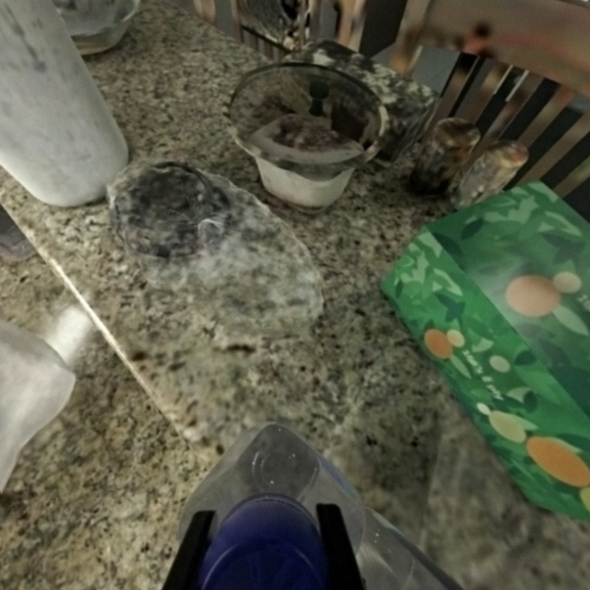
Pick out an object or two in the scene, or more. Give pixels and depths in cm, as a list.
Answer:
- green box (509,273): 19.2 cm
- wooden chair (464,14): 44.6 cm

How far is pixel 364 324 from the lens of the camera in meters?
0.267

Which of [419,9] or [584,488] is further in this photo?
[419,9]

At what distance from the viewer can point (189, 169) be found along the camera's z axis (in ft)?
1.024

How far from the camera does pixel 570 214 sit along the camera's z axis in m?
0.223

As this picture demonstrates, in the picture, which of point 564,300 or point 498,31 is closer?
point 564,300

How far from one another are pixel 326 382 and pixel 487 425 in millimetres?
138

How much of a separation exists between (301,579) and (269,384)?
194 millimetres

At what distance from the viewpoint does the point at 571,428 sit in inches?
6.07

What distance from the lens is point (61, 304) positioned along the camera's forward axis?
377 millimetres

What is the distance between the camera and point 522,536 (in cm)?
18.4

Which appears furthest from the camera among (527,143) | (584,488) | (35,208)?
(527,143)

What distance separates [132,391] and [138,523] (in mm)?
159

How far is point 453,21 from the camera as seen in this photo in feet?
1.496

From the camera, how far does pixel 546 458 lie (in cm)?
17.3

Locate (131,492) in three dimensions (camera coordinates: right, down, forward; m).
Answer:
(-0.206, 0.248, 0.259)

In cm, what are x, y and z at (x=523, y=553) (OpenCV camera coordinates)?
(17.5, 20.5, 17.9)

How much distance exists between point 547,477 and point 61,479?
49.4cm
